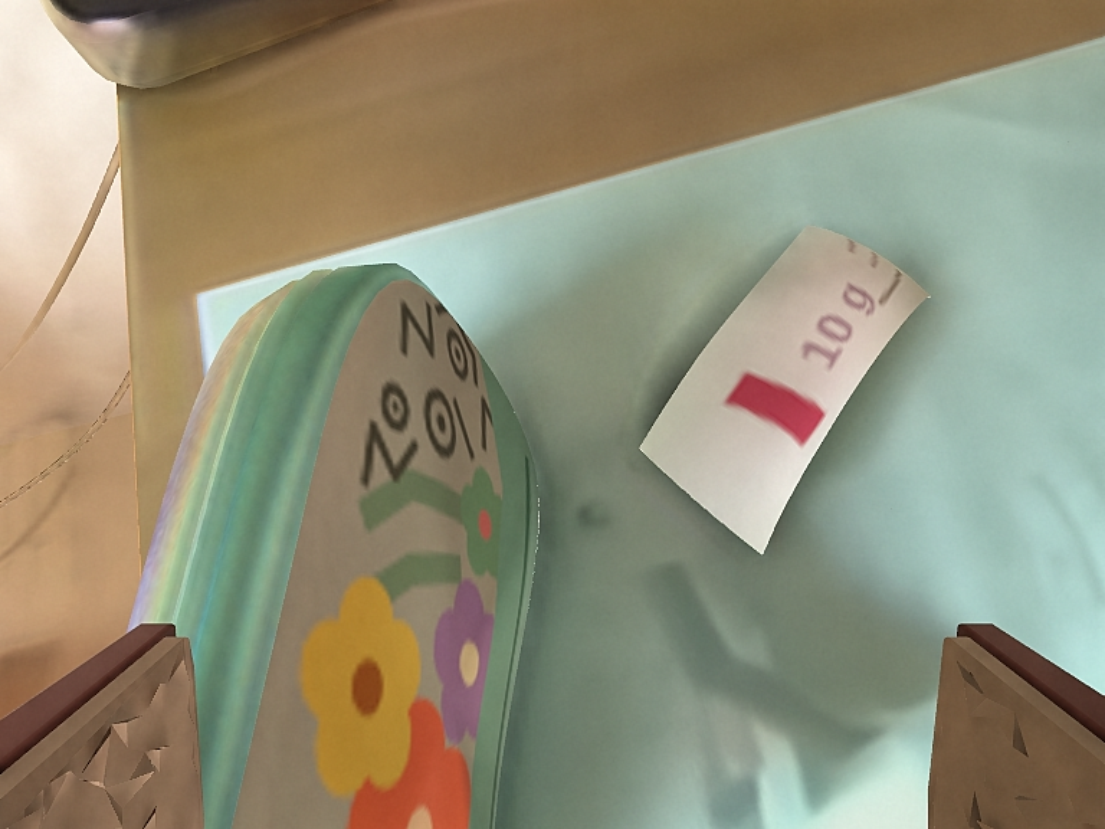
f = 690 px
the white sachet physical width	48 millimeters
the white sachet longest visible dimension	105 millimeters
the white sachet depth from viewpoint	225 millimeters
